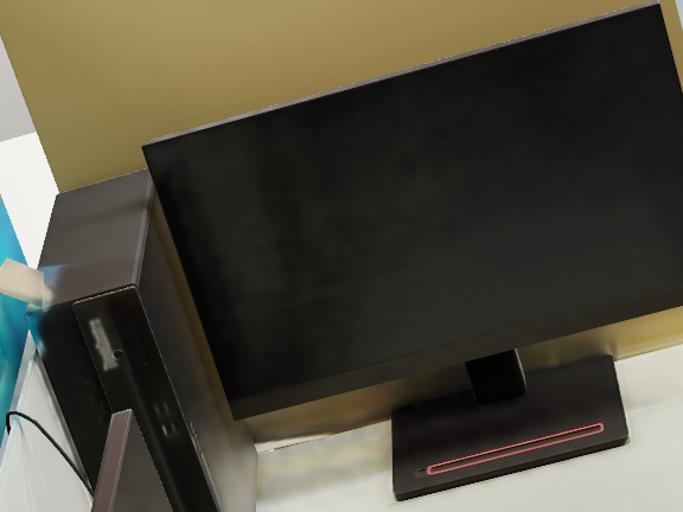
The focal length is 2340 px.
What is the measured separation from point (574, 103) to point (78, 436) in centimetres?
53.6

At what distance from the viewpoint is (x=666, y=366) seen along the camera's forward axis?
7.598ft

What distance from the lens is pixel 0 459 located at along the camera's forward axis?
6.578 ft

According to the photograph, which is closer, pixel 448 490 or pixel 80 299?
pixel 80 299

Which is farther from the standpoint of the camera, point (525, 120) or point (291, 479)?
point (291, 479)

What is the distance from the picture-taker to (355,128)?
6.988 ft

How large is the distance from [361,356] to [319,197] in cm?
16.3

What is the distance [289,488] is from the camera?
7.599 feet

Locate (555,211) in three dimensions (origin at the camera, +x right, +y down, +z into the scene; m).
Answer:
(0.196, -0.041, 2.152)

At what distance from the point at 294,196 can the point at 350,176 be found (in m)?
0.055

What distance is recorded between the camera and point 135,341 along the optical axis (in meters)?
2.019

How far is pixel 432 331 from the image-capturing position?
7.208 feet

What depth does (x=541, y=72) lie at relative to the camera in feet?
6.910

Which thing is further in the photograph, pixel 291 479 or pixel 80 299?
pixel 291 479

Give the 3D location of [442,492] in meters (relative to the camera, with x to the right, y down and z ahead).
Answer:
(0.096, 0.225, 2.223)

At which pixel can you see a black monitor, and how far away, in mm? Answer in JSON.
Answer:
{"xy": [500, 231], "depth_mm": 2160}

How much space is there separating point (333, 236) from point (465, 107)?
17.3 centimetres

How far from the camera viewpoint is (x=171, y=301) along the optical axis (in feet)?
7.059
